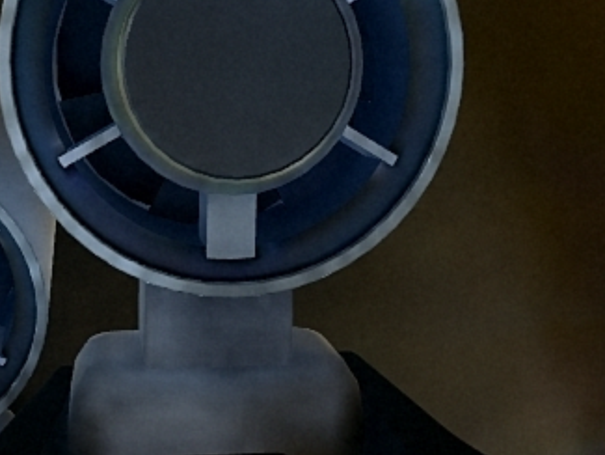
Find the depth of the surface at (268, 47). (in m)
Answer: The surface at (268, 47) sits about 0.093 m away.
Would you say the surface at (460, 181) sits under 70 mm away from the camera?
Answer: no
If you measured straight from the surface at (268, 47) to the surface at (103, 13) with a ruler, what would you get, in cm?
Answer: That's roughly 2.6 cm.
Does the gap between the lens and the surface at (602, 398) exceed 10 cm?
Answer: yes
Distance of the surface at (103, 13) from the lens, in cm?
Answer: It's 10.3 cm away.
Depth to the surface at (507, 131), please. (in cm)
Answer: Its depth is about 18.5 cm.
